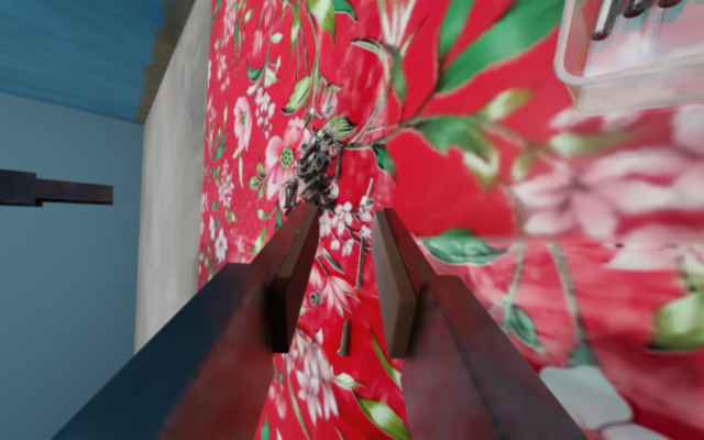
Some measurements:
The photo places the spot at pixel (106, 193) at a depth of 9.2 inches.
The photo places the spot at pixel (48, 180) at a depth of 8.2 inches.
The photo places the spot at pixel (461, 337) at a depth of 1.0 inches.
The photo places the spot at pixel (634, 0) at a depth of 2.7 inches.
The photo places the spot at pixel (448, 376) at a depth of 1.1 inches.
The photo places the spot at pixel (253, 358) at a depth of 1.4 inches.
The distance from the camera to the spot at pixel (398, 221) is 2.8 inches.
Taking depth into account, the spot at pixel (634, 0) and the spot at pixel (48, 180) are 15.0 inches apart.
